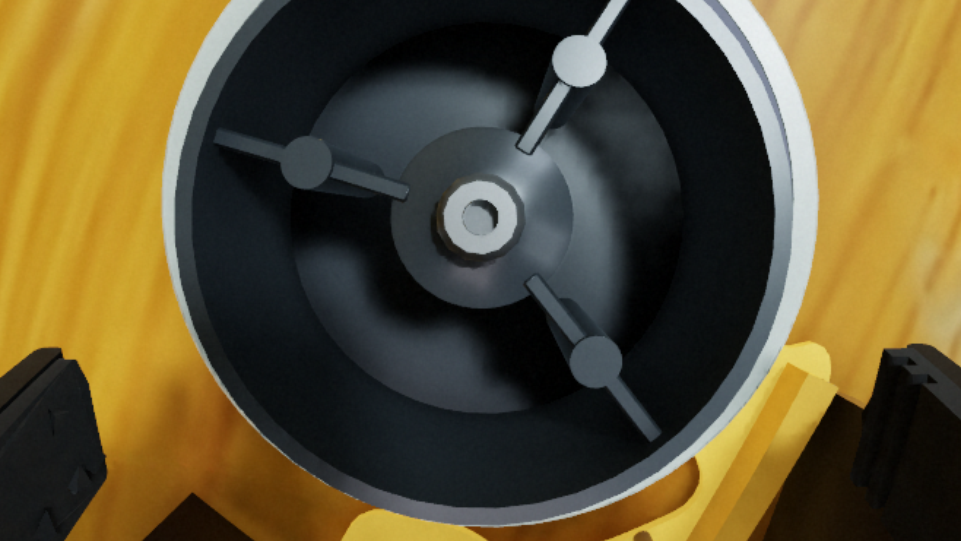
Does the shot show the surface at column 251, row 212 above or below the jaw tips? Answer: above
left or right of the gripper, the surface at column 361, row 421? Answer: left
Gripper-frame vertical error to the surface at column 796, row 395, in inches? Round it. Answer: 1in down
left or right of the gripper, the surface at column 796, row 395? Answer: right
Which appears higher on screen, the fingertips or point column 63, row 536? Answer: the fingertips
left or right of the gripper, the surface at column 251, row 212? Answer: left
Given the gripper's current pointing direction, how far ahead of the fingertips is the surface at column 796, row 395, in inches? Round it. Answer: 2in
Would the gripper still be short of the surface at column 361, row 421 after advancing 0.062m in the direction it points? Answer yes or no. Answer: no
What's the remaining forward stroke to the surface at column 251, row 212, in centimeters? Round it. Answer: 4cm
